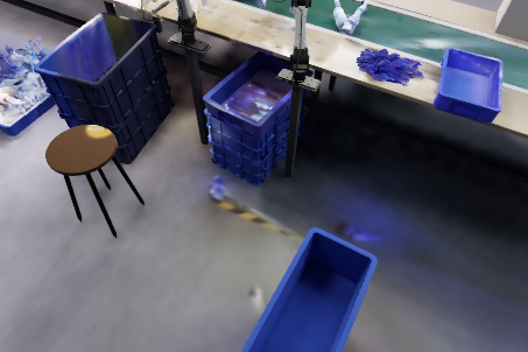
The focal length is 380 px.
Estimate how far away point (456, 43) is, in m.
2.217
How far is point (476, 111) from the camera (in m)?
1.750
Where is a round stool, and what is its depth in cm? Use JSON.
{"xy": [79, 156], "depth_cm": 172.5}
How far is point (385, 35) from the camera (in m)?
2.210
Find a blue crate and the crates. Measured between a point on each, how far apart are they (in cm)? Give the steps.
Blue crate: at (286, 350), depth ≈ 131.9 cm
Crates: at (232, 162), depth ≈ 232.1 cm
Offset in the image plane ≈ 74.7 cm
Depth offset = 232.1 - 131.9 = 100.2 cm
Straight-line distance = √(offset in the image plane² + depth offset²) = √(74.7² + 100.2²) = 125.0 cm
